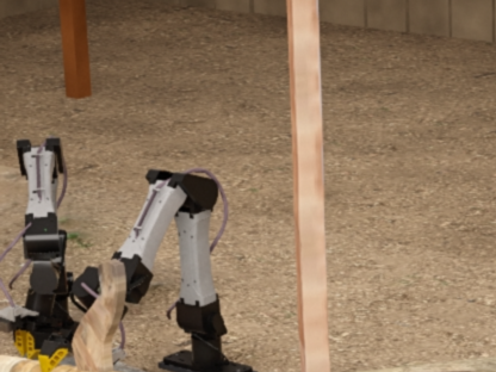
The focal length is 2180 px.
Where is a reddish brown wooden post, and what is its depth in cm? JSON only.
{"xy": [316, 357], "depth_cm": 433.9}
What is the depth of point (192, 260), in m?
4.38
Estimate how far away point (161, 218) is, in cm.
426.3
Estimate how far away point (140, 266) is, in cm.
421.3
